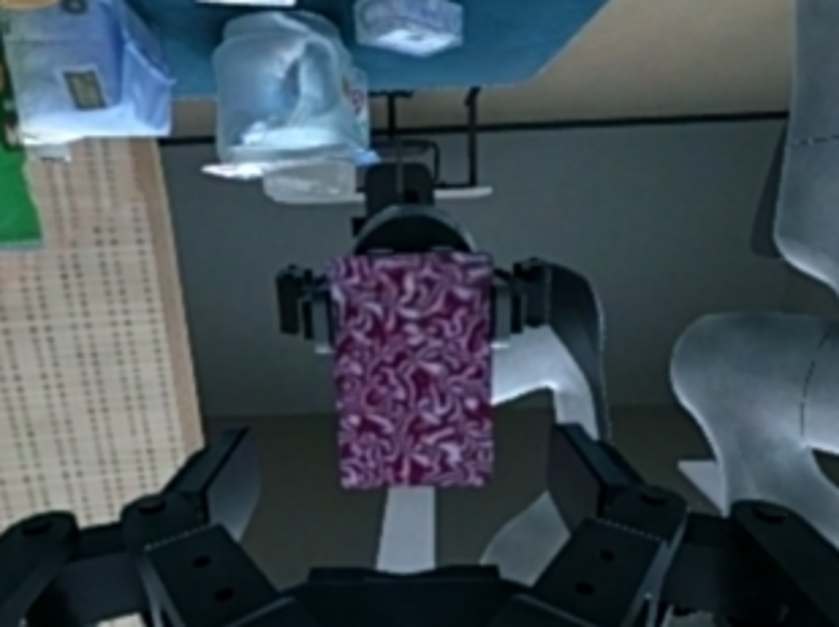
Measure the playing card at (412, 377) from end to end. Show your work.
True span: about 8.6 cm
Edge pixels: (409, 255), (416, 485)
Apparent span = sqrt((416 - 409)^2 + (485 - 255)^2) = 230 px
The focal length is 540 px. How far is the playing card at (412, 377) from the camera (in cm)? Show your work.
Distance from the camera = focal length * true span / apparent span = 540 * 8.6 / 230 = 20.2 cm
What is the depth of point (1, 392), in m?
0.92
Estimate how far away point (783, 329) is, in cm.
45.2
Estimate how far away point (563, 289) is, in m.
0.41
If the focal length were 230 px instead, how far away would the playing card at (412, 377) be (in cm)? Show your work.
Distance from the camera = focal length * true span / apparent span = 230 * 8.6 / 230 = 8.6 cm
